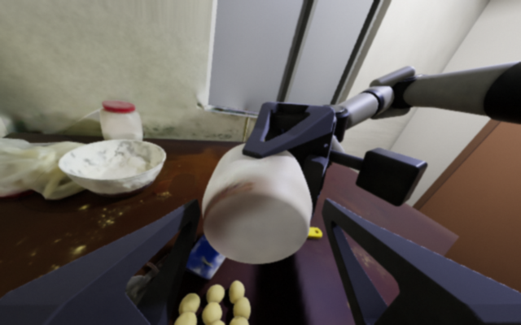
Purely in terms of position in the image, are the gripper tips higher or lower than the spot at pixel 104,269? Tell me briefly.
In the image, the gripper tips appear higher than the spot at pixel 104,269.
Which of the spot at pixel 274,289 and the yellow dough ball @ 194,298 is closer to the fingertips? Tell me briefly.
The yellow dough ball @ 194,298 sits closer.
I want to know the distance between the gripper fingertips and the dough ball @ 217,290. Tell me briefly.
About 27.4 cm straight-line.
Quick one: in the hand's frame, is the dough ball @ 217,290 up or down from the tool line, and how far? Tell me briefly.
It's 25.6 cm down.
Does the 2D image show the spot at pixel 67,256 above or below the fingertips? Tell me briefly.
The spot at pixel 67,256 appears below the fingertips in the 2D image.
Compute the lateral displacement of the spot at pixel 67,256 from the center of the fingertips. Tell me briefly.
Probably 35.6 cm to the left.
